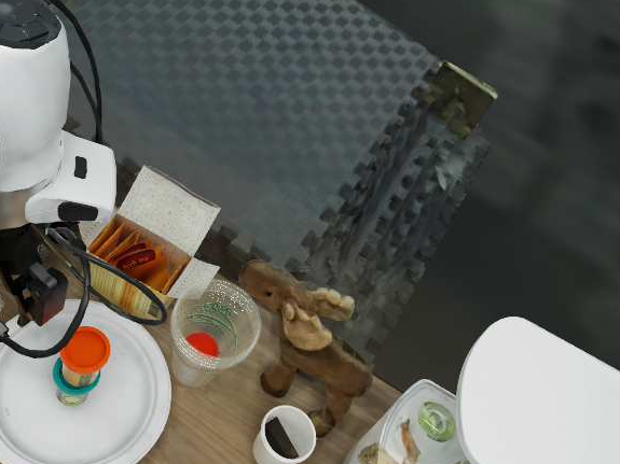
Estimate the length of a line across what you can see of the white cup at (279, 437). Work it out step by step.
Actual size ≈ 6.0 cm
Edge pixels: (260, 430), (312, 451)
Size in pixels = √((312 − 260)² + (451 − 430)²) = 56 px
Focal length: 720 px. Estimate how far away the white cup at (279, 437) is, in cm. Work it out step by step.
Depth = focal length × actual size / size in pixels = 720 × 6.0 / 56 = 77.1 cm
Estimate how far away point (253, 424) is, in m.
0.853
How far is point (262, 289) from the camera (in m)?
0.794
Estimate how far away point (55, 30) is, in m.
0.443
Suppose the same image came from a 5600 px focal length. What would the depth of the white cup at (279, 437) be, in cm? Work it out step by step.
Depth = focal length × actual size / size in pixels = 5600 × 6.0 / 56 = 600.0 cm
